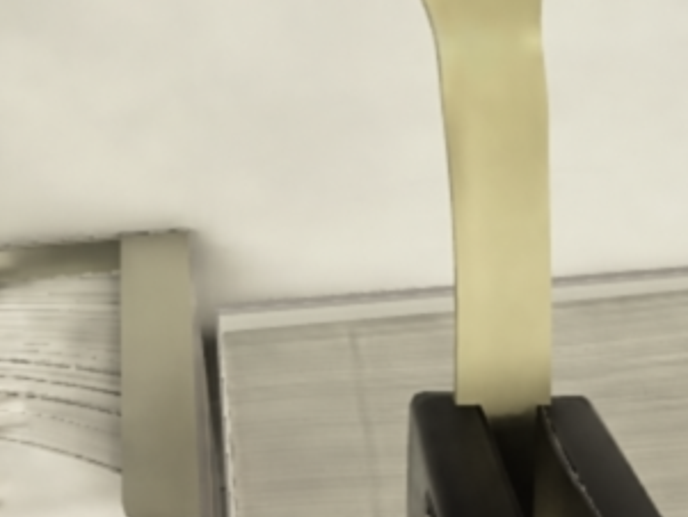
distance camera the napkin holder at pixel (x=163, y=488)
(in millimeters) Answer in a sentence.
The depth is 436 mm.

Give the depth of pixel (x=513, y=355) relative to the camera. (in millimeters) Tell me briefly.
Close to 163 mm.

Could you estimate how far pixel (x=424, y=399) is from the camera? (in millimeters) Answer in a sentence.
I'd say 164 mm.

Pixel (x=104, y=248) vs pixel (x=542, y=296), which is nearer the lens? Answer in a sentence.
I'd say pixel (x=542, y=296).

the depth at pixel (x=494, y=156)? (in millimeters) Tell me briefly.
160 mm, roughly.

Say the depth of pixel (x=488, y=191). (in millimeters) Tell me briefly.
Maybe 160 mm.

